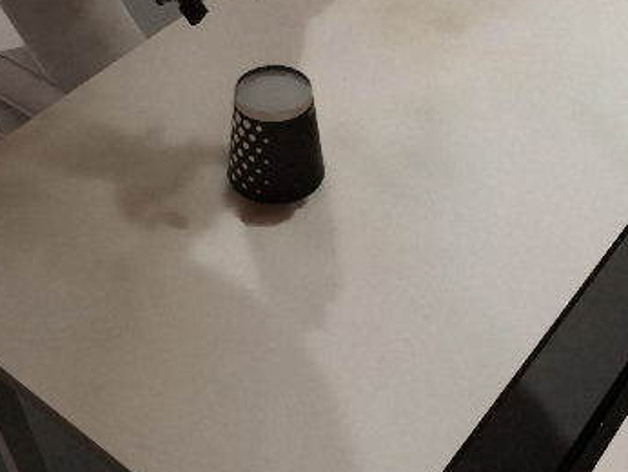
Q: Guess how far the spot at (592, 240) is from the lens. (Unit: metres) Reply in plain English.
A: The camera's distance to the spot at (592, 240) comes out to 0.763 metres.
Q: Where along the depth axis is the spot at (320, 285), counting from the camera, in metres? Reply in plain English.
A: By my estimate, the spot at (320, 285) is 0.728 metres from the camera.
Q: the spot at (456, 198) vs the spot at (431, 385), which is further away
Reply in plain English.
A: Ranking the spot at (456, 198) and the spot at (431, 385) by depth, the farther comes out as the spot at (456, 198).
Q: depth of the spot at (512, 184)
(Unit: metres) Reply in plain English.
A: By my estimate, the spot at (512, 184) is 0.808 metres from the camera.
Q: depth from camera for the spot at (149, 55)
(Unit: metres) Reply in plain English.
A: From the lens, the spot at (149, 55) is about 0.936 metres away.
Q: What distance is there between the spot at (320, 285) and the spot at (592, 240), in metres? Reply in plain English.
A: The spot at (320, 285) and the spot at (592, 240) are 0.225 metres apart.
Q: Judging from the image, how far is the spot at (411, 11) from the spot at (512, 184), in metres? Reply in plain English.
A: Going straight from the spot at (411, 11) to the spot at (512, 184) covers 0.271 metres.
